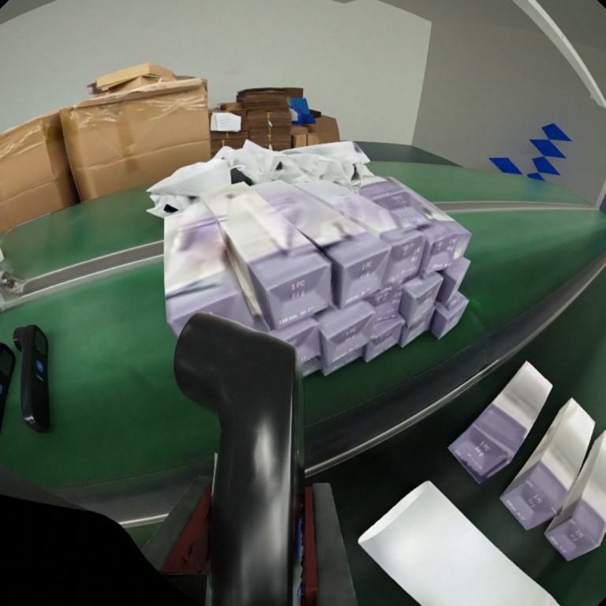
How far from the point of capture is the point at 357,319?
22.0 centimetres

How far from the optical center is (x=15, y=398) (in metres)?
0.210

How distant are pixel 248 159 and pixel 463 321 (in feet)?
1.475

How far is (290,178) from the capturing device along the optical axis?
48.1 cm

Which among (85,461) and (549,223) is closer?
(85,461)

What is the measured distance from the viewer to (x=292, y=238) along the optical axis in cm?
21.1

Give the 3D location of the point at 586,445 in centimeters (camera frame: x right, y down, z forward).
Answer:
(30.0, 15.0, 17.5)

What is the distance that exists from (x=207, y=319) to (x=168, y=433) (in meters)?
0.194

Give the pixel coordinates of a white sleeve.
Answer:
[421, 536]

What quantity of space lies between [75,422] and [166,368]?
11.9 centimetres

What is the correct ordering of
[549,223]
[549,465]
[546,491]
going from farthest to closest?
[549,223]
[549,465]
[546,491]

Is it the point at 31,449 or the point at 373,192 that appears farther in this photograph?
the point at 373,192

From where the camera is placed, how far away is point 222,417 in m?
0.074

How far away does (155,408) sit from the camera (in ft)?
0.791

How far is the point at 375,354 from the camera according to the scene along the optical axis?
301 mm

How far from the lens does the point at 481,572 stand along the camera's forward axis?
106mm

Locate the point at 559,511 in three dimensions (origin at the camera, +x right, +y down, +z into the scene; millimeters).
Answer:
(209, 170, 126)

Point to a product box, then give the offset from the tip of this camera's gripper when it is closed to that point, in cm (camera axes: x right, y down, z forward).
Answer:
(575, 426), offset (30.8, 7.2, 12.3)

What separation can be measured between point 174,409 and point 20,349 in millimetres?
233
